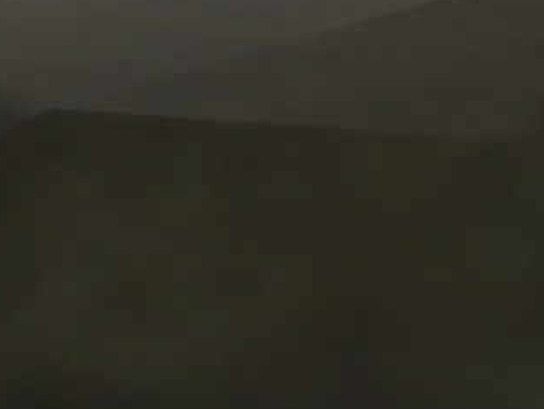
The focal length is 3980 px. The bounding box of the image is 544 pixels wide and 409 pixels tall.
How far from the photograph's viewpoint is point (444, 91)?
667mm

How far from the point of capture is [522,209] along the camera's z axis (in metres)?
0.641

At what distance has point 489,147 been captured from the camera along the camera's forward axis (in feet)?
2.123

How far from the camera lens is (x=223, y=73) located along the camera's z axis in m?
0.667

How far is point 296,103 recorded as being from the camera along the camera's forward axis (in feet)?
2.157

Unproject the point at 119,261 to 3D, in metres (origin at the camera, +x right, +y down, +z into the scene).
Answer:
(-0.024, 0.009, 0.617)

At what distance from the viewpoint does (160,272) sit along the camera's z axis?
2.020ft

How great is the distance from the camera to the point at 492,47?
68.7cm

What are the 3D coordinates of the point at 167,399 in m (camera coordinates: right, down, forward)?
(-0.016, 0.029, 0.595)

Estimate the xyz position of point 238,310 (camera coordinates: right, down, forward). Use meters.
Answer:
(-0.005, 0.016, 0.610)

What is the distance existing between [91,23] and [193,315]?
0.110 m

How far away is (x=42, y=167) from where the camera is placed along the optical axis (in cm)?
63.5

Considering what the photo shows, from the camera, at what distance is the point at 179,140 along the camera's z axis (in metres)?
0.642
